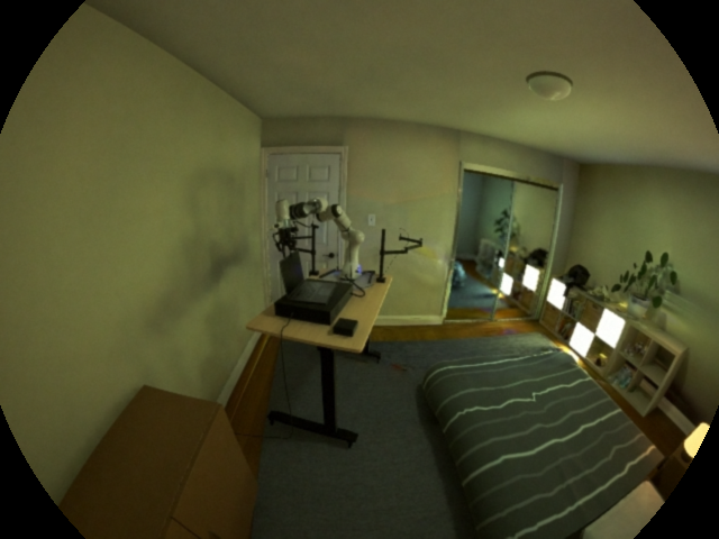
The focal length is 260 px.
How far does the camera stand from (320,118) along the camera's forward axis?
2514mm

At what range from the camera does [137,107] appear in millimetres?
731

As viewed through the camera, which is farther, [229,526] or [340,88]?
[340,88]

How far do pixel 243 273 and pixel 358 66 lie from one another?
201.6 centimetres

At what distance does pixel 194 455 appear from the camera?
63.0 cm

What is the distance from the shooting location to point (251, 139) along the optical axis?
2.262 meters

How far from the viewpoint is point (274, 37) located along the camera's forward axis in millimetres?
898

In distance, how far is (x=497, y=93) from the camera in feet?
4.576

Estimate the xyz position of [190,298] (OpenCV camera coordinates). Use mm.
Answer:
(-1066, 181, 1429)

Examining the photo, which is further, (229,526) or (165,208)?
(165,208)

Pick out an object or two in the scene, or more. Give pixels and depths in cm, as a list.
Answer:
- laptop [290, 267]: 158.8 cm

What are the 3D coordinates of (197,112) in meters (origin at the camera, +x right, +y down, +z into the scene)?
(-1.025, -0.989, 1.246)

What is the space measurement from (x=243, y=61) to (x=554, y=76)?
1.753 m

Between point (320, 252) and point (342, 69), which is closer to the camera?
point (342, 69)

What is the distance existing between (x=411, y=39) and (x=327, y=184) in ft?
6.318

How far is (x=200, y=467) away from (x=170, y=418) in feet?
0.838

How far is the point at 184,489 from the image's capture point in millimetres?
494

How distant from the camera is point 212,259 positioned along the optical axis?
1.742 metres
